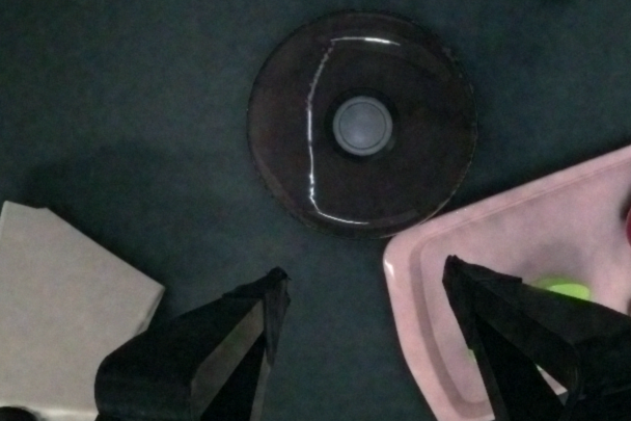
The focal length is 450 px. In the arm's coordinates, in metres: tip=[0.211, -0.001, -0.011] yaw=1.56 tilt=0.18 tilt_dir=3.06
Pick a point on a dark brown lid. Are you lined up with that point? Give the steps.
Dark brown lid: at (364, 165)
Going straight down, the gripper lands at: (358, 213)
Offset right in the image ≈ 0.003 m
Offset up in the image ≈ 0.023 m
Image right, in the arm's axes = (cos(yaw), sin(yaw)) = (cos(1.56), sin(1.56)) = (0.011, 1.000)
Image up, in the arm's axes = (-sin(yaw), cos(yaw)) = (-1.000, 0.011)
Move = offset right · image right + offset up · image up = 0.003 · (0.011, 1.000) + 0.023 · (-1.000, 0.011) = (-0.023, 0.003) m
Goal = tip + move = (0.211, -0.001) + (-0.023, 0.003) = (0.188, 0.002) m
Length of the move = √((-0.023)² + 0.003²) = 0.023 m
Lined up (within 0.02 m)? 0.023 ≥ 0.02, so no
